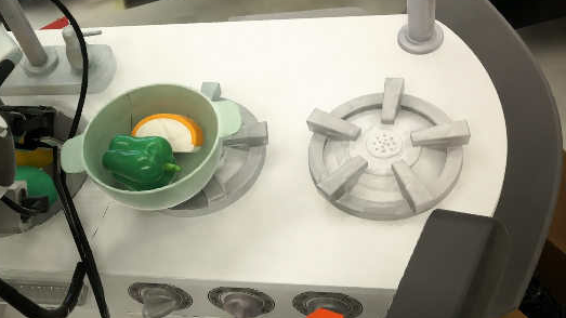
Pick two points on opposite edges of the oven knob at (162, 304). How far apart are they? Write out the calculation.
Real span: about 3.3 cm
Endpoints: (143, 304), (179, 304)
Span in the image = 179 - 143 = 36 px
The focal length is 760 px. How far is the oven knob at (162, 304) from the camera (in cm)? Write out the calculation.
Distance = focal length * real span / span in the image = 760 * 3.3 / 36 = 69.7 cm
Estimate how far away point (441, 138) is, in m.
0.636
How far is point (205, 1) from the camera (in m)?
2.154
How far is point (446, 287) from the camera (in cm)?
33.2
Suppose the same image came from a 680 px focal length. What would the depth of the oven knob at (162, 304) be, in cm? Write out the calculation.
Distance = focal length * real span / span in the image = 680 * 3.3 / 36 = 62.3 cm
